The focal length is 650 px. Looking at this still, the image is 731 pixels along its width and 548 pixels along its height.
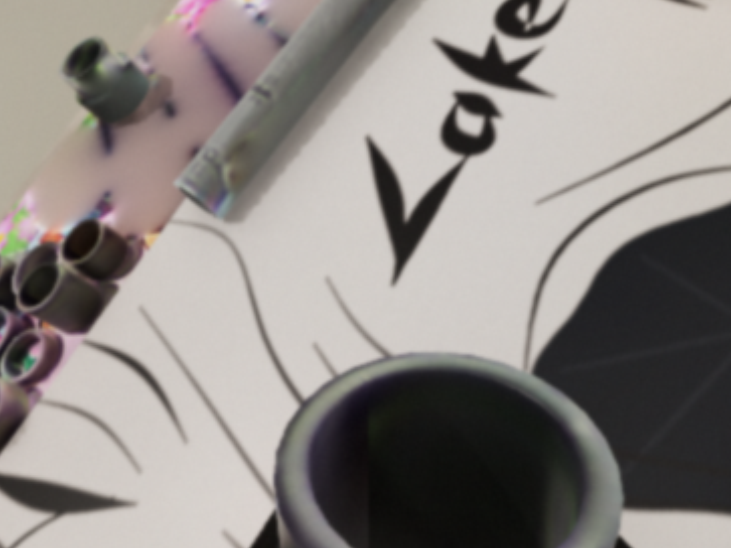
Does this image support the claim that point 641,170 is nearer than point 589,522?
No

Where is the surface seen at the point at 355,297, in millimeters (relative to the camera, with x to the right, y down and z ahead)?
(-3, 7, 199)

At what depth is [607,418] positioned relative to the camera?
0.152m

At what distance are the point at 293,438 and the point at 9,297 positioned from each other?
24.2cm

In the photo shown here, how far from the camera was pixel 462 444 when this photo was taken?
0.082 metres

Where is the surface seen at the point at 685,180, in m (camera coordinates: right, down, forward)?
(0.086, -0.025, 0.173)

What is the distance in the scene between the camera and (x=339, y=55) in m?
0.242

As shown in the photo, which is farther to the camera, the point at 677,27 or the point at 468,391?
the point at 677,27

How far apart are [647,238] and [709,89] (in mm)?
51

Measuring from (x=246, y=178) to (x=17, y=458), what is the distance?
0.411 ft

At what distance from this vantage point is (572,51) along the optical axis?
21.1 centimetres

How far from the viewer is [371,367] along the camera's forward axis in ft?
0.250

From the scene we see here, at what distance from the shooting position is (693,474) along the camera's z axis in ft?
0.455

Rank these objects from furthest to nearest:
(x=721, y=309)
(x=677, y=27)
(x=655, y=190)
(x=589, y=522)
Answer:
1. (x=677, y=27)
2. (x=655, y=190)
3. (x=721, y=309)
4. (x=589, y=522)

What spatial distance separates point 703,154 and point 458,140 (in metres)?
0.073

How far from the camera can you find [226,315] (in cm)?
21.6

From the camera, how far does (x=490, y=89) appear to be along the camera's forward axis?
0.714ft
